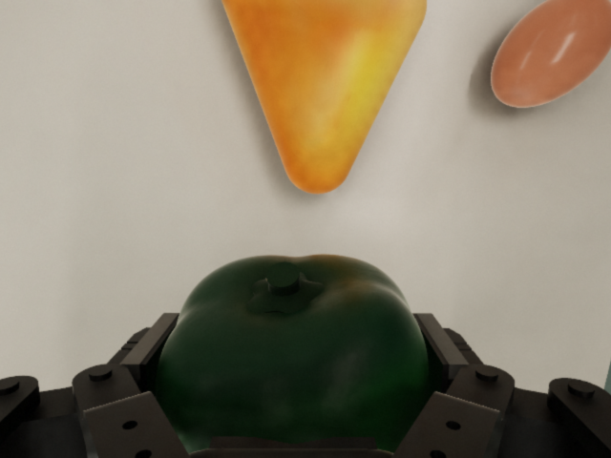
| distance between the point at column 153, row 256 and the brown egg at column 572, row 49 | 232 mm |
| the point at column 306, row 233 or the brown egg at column 572, row 49 in front | the brown egg at column 572, row 49 |
| line length the point at column 418, row 181 to the point at column 306, row 233 | 69 mm |
| farther object (the point at column 375, row 161 | the point at column 406, row 355) | the point at column 375, row 161 |
| the point at column 418, row 181 depth estimate | 248 mm |
